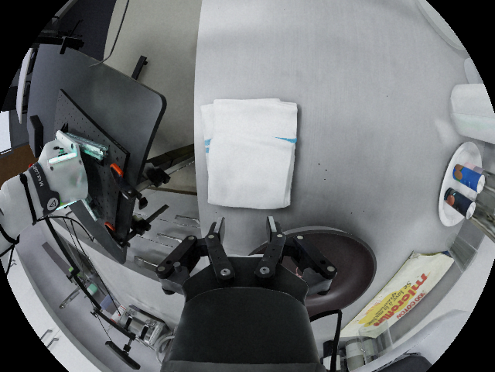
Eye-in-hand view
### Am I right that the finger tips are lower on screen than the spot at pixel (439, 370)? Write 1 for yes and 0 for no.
0

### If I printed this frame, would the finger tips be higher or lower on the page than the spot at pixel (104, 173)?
lower

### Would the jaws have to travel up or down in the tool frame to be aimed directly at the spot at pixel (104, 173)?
up

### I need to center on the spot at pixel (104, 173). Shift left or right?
left

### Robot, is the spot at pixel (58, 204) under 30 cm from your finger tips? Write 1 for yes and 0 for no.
0

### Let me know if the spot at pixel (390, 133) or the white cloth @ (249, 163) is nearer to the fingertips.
the white cloth @ (249, 163)

